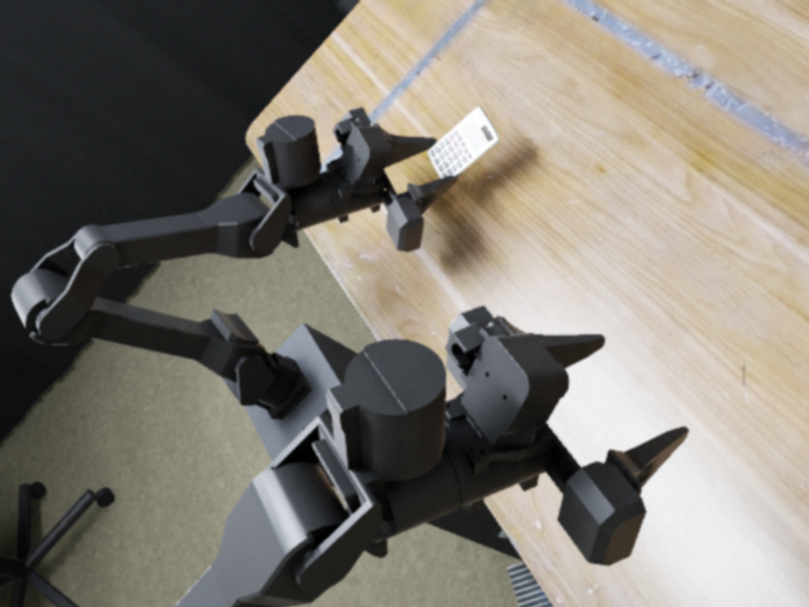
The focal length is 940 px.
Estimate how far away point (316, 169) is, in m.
1.06
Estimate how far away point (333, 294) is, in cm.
253.5
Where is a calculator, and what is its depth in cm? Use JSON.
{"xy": [475, 124], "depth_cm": 111.6}
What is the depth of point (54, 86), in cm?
259.0
